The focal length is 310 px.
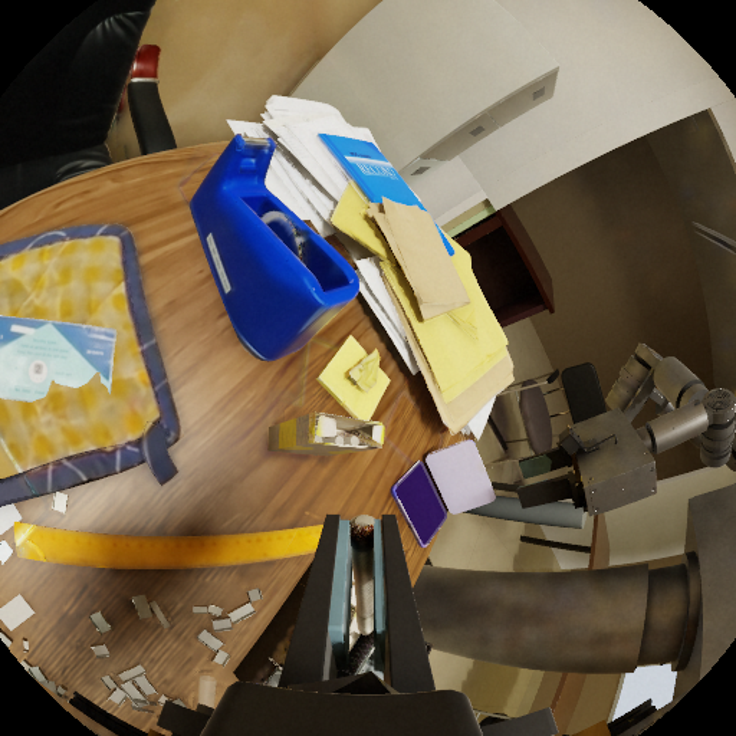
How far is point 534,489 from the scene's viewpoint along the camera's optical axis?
313 millimetres

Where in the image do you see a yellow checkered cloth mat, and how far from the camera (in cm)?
(101, 291), 18.3 cm

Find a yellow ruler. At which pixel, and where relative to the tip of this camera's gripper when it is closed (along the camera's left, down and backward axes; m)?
(124, 546), offset (0.173, 0.070, -0.061)

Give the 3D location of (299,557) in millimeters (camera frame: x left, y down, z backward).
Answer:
(62, 173, -247)

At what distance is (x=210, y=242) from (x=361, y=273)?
20.3cm

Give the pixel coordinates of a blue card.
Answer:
(22,350)

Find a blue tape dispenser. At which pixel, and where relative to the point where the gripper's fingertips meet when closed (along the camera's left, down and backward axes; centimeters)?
(309, 279), offset (4.0, -12.3, -12.9)

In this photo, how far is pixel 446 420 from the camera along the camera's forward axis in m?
0.393

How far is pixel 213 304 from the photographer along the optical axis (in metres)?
0.266

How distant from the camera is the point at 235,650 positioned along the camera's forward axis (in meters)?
0.172

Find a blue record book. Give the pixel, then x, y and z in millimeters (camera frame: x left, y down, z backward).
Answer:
(383,181), at (-26, -319, -475)

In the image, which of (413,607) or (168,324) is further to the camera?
(168,324)

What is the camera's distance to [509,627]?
0.913 feet

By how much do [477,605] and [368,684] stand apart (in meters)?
0.456

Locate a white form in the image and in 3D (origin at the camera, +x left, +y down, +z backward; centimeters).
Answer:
(291,144), at (11.0, -31.9, -36.1)

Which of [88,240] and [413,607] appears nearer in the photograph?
[413,607]

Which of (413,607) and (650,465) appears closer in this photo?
(413,607)

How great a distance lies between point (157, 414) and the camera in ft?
0.657

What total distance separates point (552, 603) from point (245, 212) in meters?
0.544

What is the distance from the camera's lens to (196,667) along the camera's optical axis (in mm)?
143

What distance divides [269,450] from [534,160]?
1.567 m

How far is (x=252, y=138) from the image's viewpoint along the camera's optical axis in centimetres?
22.3

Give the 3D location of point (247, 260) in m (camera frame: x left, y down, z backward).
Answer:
(0.101, -0.090, -0.242)
